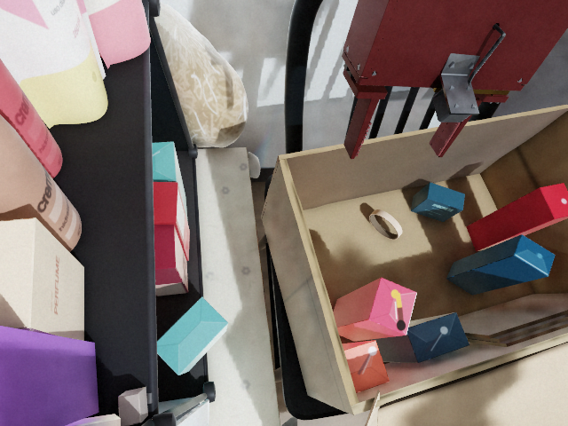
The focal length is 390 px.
Which is the more faraway one, the spot at x=85, y=127 or the teal box at x=205, y=331?
[A] the spot at x=85, y=127
[B] the teal box at x=205, y=331
[B] the teal box at x=205, y=331
What's the distance to the blue box at x=510, y=253 from the camera position?
[A] 944mm
[B] 573mm
[B] 573mm
Is the camera closer to the spot at x=519, y=201 than to the spot at x=214, y=189?
[A] Yes
[B] No
[A] Yes
Figure out whether the spot at x=188, y=372 or the spot at x=4, y=374 is nearer the camera.
[A] the spot at x=4, y=374
[B] the spot at x=188, y=372
[A] the spot at x=4, y=374
